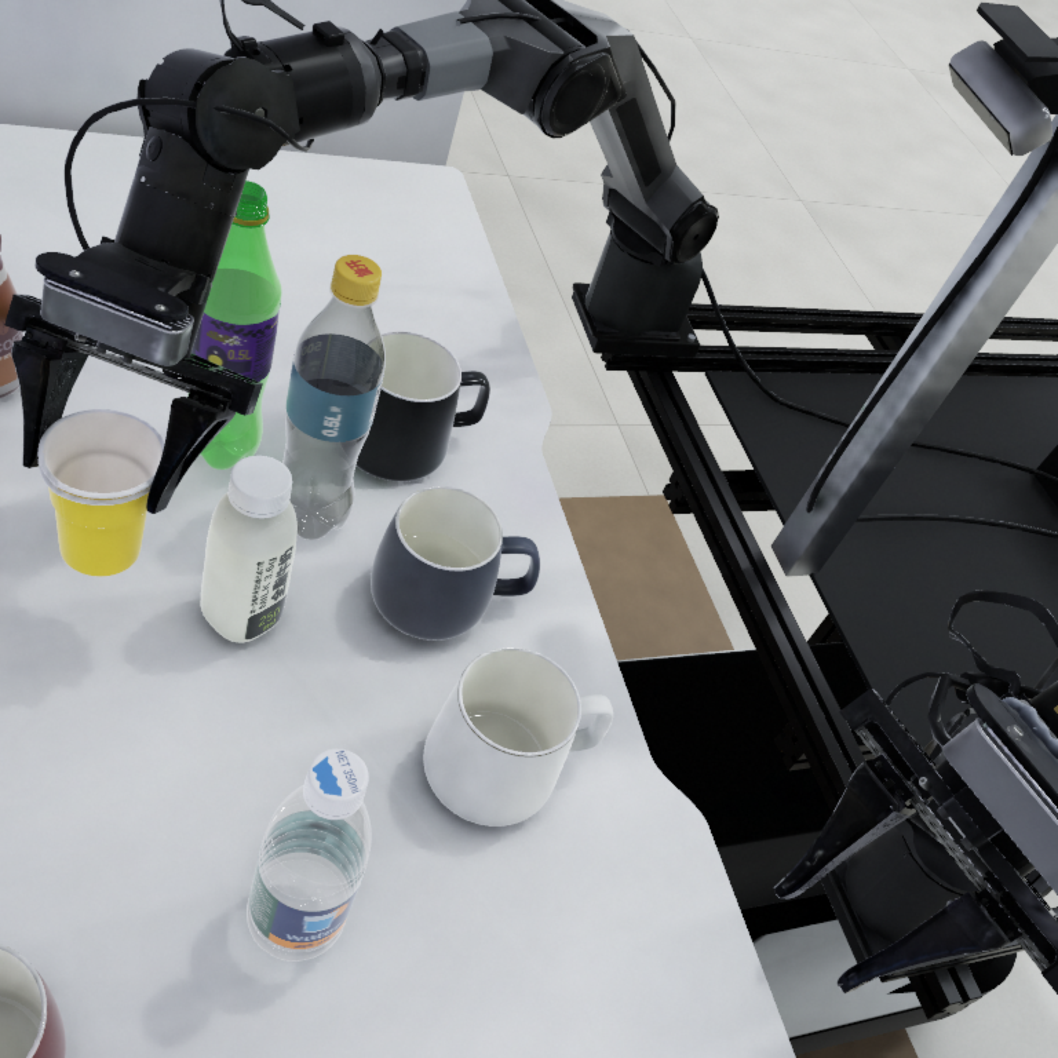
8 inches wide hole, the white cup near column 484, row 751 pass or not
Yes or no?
yes
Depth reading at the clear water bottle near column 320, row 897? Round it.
24 inches
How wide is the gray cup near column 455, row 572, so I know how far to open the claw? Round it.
4 inches
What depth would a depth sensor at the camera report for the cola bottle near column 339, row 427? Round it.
31 inches
